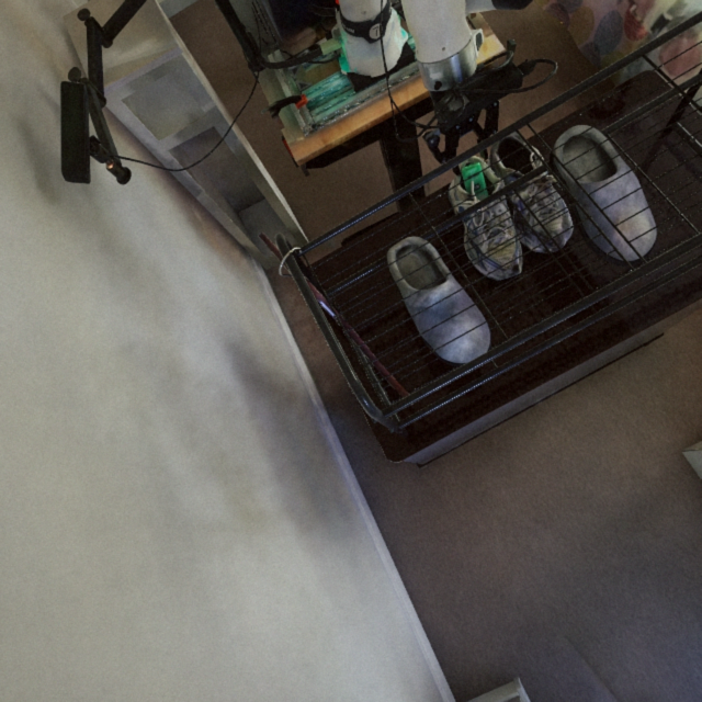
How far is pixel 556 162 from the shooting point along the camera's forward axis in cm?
79.9

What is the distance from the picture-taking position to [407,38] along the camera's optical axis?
1173 millimetres

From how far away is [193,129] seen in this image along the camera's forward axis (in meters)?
1.243

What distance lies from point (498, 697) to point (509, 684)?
6.1 centimetres

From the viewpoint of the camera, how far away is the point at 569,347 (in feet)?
2.937

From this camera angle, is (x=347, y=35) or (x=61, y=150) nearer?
(x=61, y=150)

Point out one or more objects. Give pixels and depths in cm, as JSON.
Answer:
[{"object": "black metal shoe rack", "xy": [319, 317], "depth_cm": 57.0}]

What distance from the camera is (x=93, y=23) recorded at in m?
0.963

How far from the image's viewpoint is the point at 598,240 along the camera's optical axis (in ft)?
2.483

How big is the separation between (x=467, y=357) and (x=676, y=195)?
59.4cm

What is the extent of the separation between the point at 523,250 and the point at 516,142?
0.738 feet

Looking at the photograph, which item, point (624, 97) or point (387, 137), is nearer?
point (624, 97)

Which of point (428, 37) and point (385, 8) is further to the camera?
point (385, 8)

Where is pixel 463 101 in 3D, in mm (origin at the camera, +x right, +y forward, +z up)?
(166, 676, 368)

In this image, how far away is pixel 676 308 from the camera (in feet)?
2.857

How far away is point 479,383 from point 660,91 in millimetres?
792

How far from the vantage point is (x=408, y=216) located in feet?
3.419

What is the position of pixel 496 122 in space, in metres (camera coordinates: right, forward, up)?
(0.262, 0.825, 0.412)
